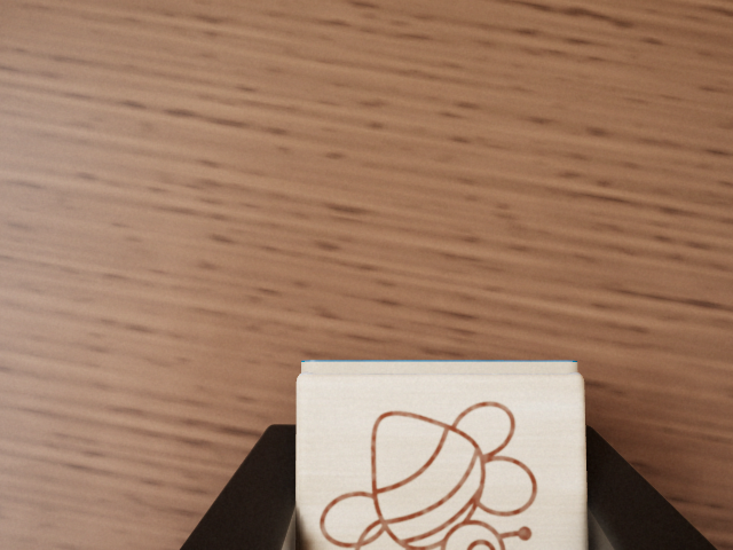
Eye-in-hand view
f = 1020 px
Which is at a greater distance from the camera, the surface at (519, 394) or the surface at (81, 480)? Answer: The surface at (81, 480)
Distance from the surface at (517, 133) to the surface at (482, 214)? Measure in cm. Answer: 1.4 centimetres
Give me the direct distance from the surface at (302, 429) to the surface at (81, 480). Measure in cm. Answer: 6.3 centimetres
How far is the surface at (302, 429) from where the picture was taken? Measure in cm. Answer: 10.3 centimetres
